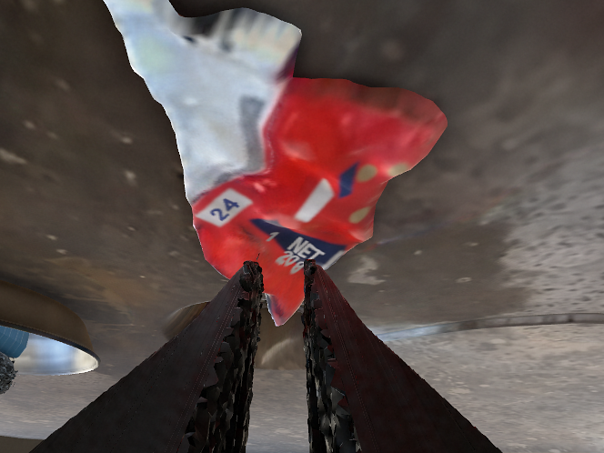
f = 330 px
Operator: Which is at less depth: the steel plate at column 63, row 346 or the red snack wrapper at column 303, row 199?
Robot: the red snack wrapper
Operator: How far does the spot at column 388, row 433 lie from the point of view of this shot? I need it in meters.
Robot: 0.039 m
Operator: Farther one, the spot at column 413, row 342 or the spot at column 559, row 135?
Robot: the spot at column 413, row 342
